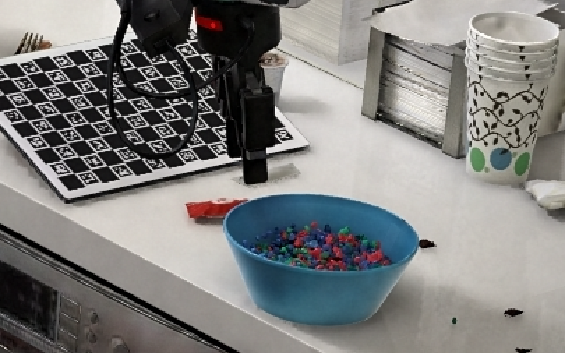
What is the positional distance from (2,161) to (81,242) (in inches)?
6.37

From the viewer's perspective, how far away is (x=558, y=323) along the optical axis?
386.9 cm

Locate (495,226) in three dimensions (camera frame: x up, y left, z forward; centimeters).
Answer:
(-4.7, -20.1, 406.3)

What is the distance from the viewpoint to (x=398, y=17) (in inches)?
166.83

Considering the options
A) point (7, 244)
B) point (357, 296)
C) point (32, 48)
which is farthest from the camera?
point (32, 48)

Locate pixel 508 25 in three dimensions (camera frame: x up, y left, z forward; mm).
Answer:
(146, -218, 4171)

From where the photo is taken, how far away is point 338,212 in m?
3.918

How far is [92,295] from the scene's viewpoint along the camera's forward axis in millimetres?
3968

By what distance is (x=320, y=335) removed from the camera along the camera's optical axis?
3.795m

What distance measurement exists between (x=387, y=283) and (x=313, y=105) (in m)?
0.537

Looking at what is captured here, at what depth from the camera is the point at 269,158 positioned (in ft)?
13.675

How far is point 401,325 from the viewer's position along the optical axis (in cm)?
383.1

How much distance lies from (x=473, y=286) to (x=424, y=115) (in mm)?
363

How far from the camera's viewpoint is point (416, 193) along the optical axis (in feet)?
13.521

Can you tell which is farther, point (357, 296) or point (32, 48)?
point (32, 48)

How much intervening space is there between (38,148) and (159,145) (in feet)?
0.420
